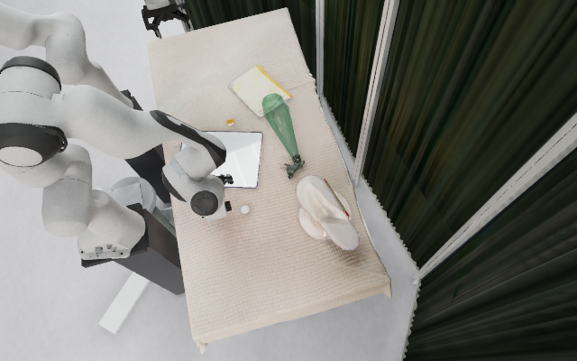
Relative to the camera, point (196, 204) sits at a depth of 1.0m.
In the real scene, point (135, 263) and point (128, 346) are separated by 0.7m, point to point.
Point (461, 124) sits 1.1m from the camera.
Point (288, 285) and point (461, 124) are 0.7m apart.
